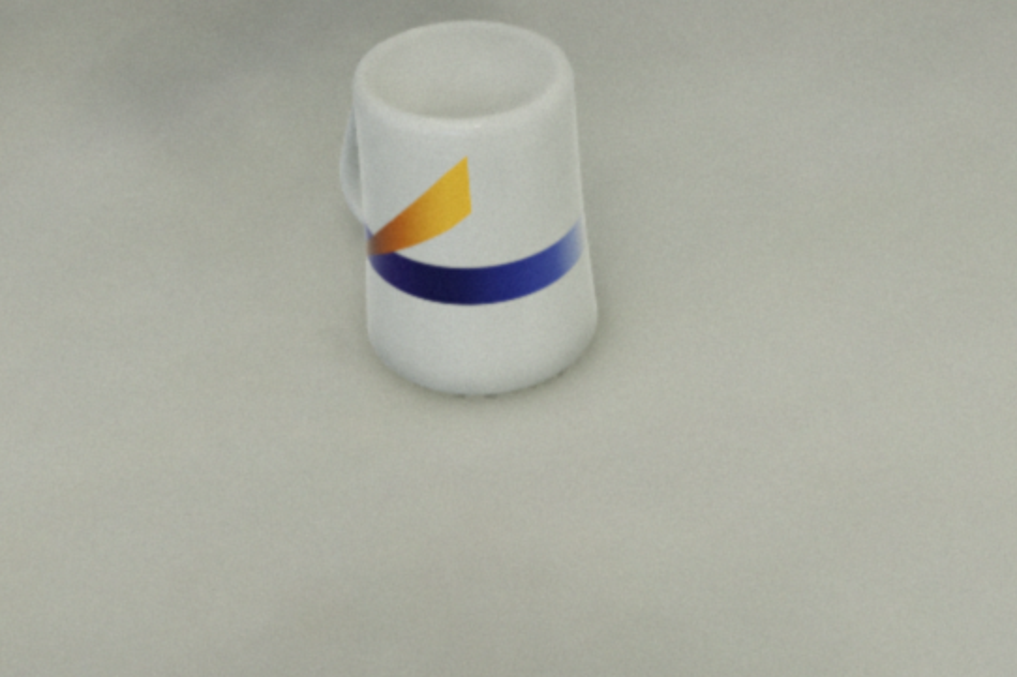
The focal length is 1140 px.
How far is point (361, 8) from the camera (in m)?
0.590
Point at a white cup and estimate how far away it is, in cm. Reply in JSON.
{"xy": [492, 119], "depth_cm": 32.5}
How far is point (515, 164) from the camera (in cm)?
33.5
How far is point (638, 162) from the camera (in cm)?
48.8
